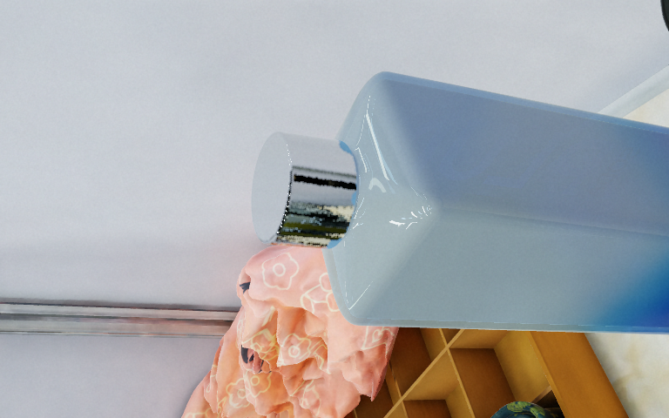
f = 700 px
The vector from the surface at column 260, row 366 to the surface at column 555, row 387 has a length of 13 in.
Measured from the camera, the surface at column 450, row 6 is 16 in away.
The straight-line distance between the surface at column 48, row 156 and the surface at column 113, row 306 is 17 in.
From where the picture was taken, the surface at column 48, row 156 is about 21 in away.
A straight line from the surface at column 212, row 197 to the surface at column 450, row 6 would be 12 in long.
